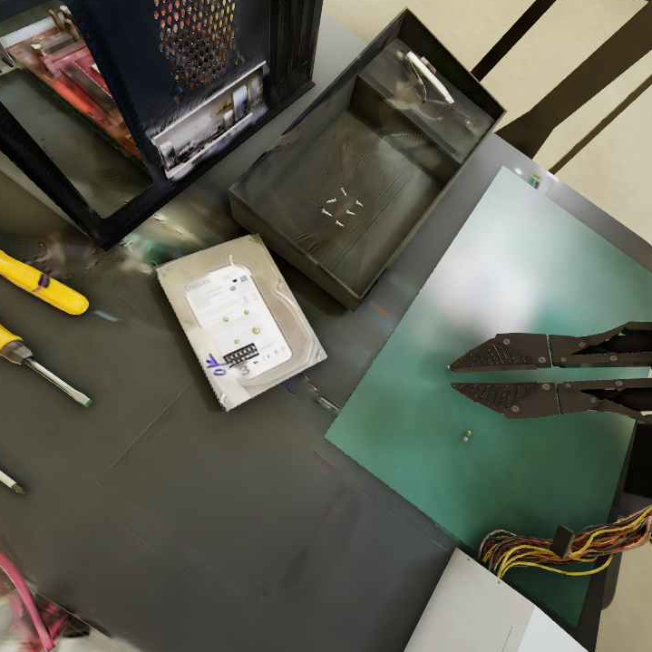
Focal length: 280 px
Roughly how far is the black tray seen at 366,139 from the power cable seen at 637,515 in the actual scene?
(1) 177mm
(2) 248mm
(3) 488mm
(4) 348mm
3
Which of these two is further from the camera: the black tray seen at 366,139, the silver hard drive seen at 246,264?
(1) the black tray
(2) the silver hard drive
1
Measure the straight-line distance from the point at 245,390 to the silver hard drive seen at 246,264.
(1) 58mm
(2) 29mm
(3) 115mm
3
What's the distance to the power cable seen at 637,515 from the camera position?
(1) 264mm
(2) 424mm
(3) 682mm
(4) 1094mm
1
How far does the point at 473,370 sit from the point at 516,498?
(1) 261mm
(2) 140mm
2
Farther one, the point at 570,592 or the point at 7,337?
(1) the point at 7,337
(2) the point at 570,592
2
